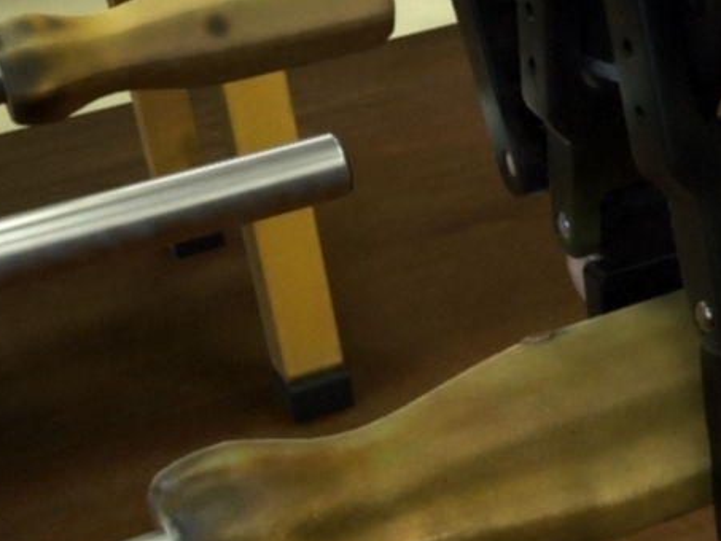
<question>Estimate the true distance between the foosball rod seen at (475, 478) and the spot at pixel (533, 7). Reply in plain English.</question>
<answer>Roughly 7 cm in a straight line.</answer>
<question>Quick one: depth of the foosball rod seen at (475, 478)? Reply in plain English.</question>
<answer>The foosball rod seen at (475, 478) sits about 23 cm away.</answer>
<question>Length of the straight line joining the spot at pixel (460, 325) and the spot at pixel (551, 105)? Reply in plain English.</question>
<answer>Just about 191 cm.</answer>
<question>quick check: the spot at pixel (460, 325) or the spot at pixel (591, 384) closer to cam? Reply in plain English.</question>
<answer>The spot at pixel (591, 384) is in front.</answer>
